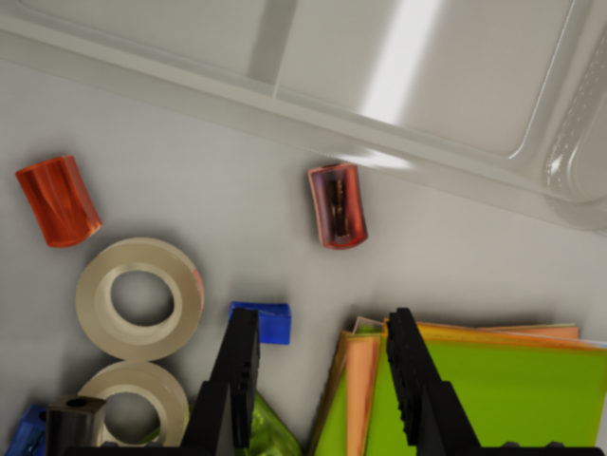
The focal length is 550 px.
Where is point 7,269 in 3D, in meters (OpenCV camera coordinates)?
(-0.122, 0.017, 0.225)

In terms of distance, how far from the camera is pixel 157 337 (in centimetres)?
22.3

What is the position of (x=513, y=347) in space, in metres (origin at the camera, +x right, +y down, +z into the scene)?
(0.087, 0.049, 0.226)

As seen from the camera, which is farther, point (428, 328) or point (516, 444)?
point (428, 328)

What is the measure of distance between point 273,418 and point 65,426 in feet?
0.28

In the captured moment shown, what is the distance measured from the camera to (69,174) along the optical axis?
208mm

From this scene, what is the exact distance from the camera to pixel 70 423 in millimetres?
212

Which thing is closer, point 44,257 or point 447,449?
point 447,449

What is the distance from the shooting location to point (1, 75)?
21.1cm

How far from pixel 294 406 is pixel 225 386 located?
13.7 centimetres

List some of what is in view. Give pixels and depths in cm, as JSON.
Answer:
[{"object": "tape roll", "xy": [120, 347], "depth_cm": 22.2}, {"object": "red sharpener", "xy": [45, 194], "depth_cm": 20.9}]

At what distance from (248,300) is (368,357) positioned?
5.7 cm

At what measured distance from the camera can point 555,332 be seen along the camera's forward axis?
23.6 cm

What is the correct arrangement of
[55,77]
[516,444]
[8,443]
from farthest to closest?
[8,443]
[55,77]
[516,444]

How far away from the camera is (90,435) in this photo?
8.32 inches

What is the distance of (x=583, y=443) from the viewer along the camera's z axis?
238 millimetres

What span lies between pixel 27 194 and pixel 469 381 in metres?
0.19

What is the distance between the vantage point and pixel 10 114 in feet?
0.70
